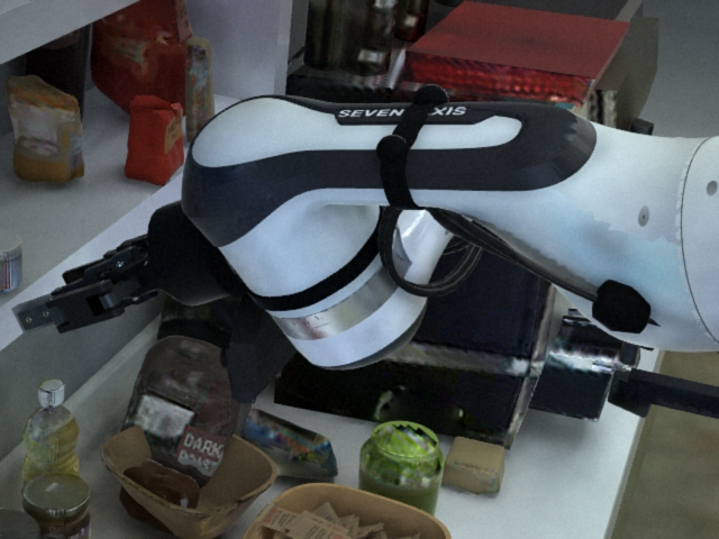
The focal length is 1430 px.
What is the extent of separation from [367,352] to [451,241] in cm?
13.2

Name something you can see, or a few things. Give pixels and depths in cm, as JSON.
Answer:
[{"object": "oil bottle", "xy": [49, 450], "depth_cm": 158.8}, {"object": "pouch", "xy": [28, 97], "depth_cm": 132.9}, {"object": "basket", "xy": [167, 511], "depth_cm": 163.8}, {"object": "cylinder", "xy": [374, 49], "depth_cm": 179.9}]

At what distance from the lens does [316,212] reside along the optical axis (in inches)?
31.88

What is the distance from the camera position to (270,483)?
1.677m

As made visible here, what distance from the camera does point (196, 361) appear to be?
1.797m

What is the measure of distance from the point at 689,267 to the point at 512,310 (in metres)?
1.150

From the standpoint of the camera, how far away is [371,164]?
76.2 centimetres

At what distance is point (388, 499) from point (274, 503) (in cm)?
13.2

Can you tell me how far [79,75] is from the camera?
1493mm

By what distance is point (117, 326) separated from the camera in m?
1.884

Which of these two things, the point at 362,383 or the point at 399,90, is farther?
the point at 362,383

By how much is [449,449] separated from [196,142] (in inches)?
43.51

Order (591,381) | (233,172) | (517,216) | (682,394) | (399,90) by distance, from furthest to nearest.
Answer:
1. (591,381)
2. (399,90)
3. (682,394)
4. (233,172)
5. (517,216)

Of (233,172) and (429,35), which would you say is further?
(429,35)

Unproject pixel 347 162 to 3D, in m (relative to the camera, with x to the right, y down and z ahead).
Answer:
(-0.006, -0.058, 0.770)

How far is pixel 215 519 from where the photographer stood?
1.641m

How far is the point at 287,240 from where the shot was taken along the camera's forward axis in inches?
32.17

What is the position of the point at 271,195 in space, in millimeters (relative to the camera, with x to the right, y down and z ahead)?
(-49, -41, 796)
